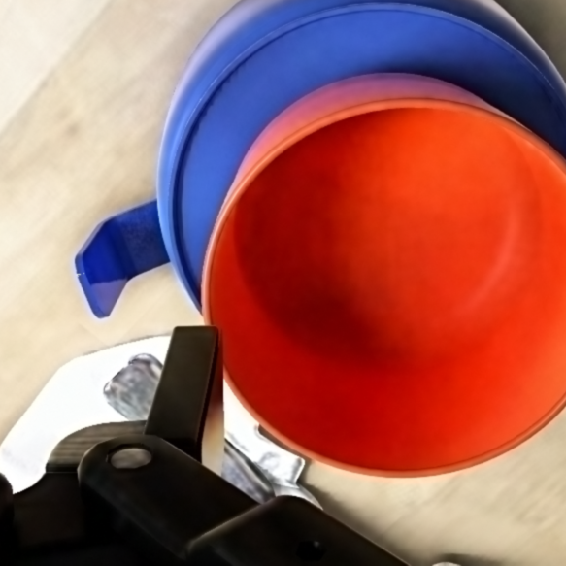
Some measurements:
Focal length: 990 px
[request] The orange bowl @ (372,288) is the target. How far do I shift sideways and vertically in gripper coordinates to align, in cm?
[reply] To line the gripper up with the orange bowl @ (372,288) in its own frame, it should move 1.3cm to the left and 1.1cm down.
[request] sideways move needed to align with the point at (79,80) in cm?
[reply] 8.9cm to the left to line up with the point at (79,80).
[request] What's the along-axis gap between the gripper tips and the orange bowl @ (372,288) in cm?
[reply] Something like 5.5cm.
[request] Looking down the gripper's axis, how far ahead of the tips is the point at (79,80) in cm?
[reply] That'd be 10.6cm.
